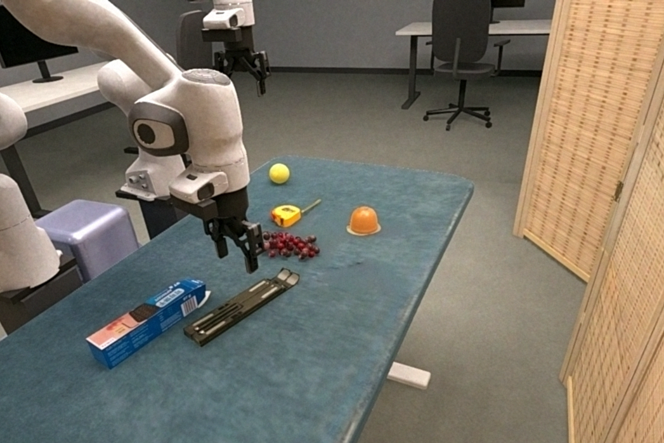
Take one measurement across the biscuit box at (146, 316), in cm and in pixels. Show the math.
Physical span ~ 6.7 cm
Edge pixels: (139, 305), (159, 335)
Span in the image = sqrt((159 - 139)**2 + (335 - 305)**2) = 36 px
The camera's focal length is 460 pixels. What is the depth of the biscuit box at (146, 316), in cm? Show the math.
Distance = focal length * physical span / span in the image = 460 * 6.7 / 36 = 85.6 cm
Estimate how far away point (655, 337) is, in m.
0.850
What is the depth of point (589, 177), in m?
1.955
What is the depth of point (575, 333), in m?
1.520
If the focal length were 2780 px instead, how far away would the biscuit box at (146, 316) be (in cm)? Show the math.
Distance = focal length * physical span / span in the image = 2780 * 6.7 / 36 = 517.4 cm
